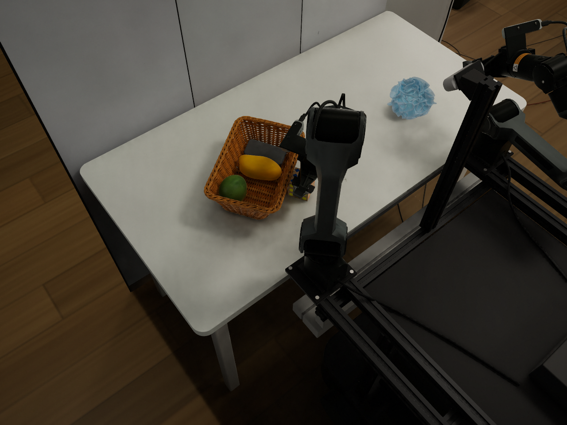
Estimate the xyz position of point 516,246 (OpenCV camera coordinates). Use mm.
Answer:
(573, 83, 1249)

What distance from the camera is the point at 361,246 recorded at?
2.122 meters

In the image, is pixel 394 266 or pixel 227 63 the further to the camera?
pixel 227 63

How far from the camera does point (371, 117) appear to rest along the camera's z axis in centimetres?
150.2

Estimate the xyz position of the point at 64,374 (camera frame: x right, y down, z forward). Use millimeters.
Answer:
(-779, 576, 1805)

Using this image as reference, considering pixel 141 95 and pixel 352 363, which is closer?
pixel 141 95

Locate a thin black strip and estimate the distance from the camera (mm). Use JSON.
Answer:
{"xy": [493, 367], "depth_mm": 1068}

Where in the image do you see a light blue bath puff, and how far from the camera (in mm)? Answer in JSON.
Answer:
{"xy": [419, 101], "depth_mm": 1418}

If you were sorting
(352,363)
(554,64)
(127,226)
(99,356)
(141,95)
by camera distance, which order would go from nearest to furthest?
(554,64) < (127,226) < (141,95) < (352,363) < (99,356)

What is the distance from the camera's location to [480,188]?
136.5 cm

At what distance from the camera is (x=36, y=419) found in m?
1.718

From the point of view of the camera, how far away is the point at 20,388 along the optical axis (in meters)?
1.776

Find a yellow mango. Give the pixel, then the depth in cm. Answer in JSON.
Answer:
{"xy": [257, 167], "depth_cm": 130.2}

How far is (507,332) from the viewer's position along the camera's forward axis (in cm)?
112.1

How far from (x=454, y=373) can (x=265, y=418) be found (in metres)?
0.863

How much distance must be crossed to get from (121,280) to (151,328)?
0.247 metres

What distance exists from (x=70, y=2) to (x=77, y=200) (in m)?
1.310

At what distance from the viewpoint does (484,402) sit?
103.5 centimetres

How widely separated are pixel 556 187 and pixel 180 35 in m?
1.844

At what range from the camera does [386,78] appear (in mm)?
1604
